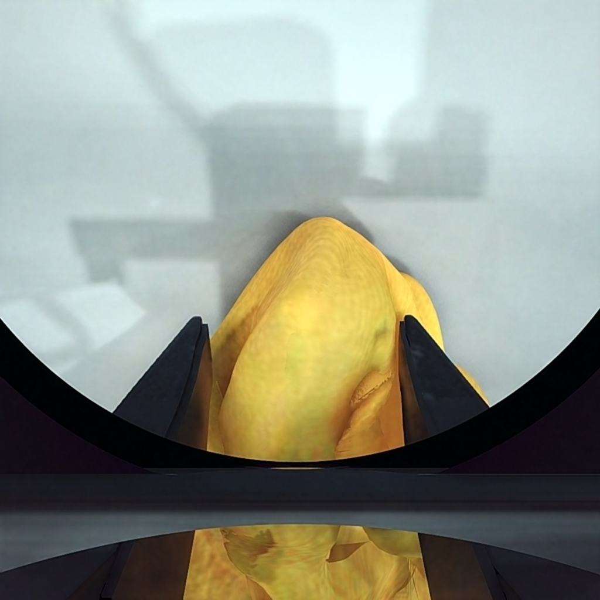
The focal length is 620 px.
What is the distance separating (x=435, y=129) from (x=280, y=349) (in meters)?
0.055

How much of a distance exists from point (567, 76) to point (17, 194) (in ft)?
0.367

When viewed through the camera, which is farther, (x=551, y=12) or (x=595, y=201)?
(x=595, y=201)

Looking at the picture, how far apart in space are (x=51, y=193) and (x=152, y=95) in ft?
0.106

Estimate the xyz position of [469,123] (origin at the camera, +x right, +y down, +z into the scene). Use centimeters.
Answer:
(3.3, -3.4, 12.1)

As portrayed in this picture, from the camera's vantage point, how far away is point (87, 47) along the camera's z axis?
11.3cm

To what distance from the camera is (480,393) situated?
0.141 m

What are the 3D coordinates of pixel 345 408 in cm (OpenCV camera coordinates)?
(0.8, 1.9, 10.7)

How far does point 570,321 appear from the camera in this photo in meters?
0.154

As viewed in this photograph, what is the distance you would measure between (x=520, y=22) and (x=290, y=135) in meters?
0.046

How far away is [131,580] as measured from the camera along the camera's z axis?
0.075 metres

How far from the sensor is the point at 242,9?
108 mm

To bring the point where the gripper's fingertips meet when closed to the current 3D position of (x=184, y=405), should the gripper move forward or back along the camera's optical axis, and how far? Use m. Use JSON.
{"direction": "back", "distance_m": 0.025}

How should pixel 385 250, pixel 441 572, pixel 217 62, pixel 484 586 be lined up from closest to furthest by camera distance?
pixel 484 586 < pixel 441 572 < pixel 217 62 < pixel 385 250

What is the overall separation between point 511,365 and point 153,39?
116mm

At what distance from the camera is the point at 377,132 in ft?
0.402

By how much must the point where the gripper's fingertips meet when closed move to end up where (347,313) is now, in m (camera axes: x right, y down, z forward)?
(0.007, -0.004, -0.018)

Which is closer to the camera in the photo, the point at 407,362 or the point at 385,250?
the point at 407,362

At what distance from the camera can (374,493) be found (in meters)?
0.018

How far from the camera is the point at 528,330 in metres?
0.155

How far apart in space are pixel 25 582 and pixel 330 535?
0.196 ft

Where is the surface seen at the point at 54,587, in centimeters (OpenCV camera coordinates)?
(-2.4, 2.9, 6.2)

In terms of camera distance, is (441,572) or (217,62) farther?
(217,62)

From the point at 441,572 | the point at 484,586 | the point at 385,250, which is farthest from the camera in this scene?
the point at 385,250

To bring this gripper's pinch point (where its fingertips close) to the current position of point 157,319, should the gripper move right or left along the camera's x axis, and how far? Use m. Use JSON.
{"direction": "left", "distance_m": 0.035}

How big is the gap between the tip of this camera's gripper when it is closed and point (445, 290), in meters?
0.043

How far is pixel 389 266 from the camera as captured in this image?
4.88 inches
